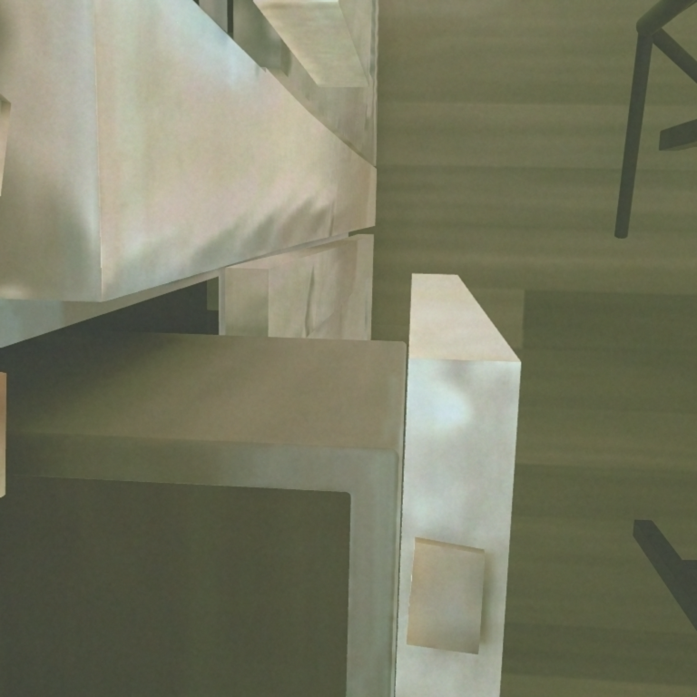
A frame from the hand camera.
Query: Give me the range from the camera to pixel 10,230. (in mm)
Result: Roughly 135 millimetres from the viewpoint.
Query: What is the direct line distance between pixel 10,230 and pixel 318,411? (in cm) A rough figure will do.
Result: Straight line: 9 centimetres.
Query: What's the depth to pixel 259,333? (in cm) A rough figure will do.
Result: I'd estimate 33 centimetres.
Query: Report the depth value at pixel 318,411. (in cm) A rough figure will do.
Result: 20 centimetres from the camera.
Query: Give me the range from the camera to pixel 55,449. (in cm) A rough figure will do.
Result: Approximately 17 centimetres.
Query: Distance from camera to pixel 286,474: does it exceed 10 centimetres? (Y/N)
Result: Y
